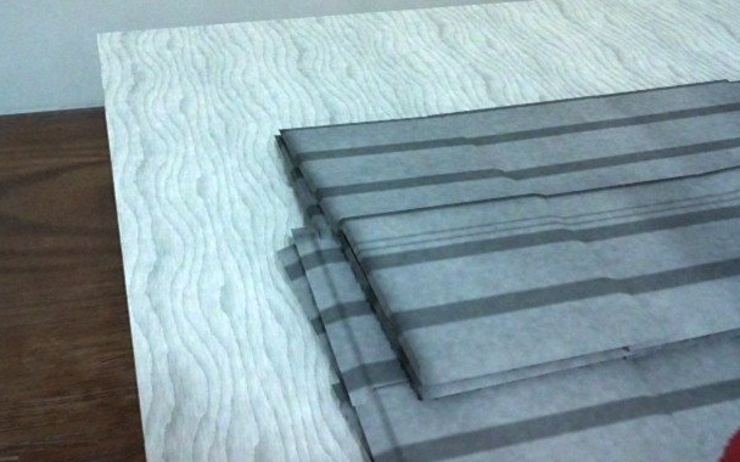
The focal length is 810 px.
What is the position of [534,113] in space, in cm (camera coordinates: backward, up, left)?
(-34.4, 5.0, -7.0)

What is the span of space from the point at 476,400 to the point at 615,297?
0.057 metres

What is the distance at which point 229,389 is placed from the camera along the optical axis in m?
0.224

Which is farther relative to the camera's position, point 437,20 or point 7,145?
point 7,145

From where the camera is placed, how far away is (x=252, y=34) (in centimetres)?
41.4

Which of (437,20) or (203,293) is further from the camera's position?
(437,20)

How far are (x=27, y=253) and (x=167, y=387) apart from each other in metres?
0.215

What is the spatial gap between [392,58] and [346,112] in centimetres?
6.0

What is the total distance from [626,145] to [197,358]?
0.192m

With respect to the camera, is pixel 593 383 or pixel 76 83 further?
pixel 76 83

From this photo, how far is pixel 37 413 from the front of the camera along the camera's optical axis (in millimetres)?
323

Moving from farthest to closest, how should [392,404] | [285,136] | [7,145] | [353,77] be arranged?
[7,145] → [353,77] → [285,136] → [392,404]

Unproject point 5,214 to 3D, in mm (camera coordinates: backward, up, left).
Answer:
(-427, 9, 193)

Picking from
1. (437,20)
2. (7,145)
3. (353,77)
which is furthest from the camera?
(7,145)

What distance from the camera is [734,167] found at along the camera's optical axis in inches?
12.10

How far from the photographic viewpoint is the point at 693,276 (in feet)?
0.831

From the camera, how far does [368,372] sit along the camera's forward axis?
0.718 ft

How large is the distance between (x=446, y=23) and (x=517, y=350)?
26.3cm

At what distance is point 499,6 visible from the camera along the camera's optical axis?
0.462m

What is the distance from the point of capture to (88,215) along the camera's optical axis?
0.430 meters

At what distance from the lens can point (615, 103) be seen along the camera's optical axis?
0.355m

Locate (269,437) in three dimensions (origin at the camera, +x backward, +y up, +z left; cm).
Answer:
(-21.2, -5.4, 2.6)

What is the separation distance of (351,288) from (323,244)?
23 millimetres
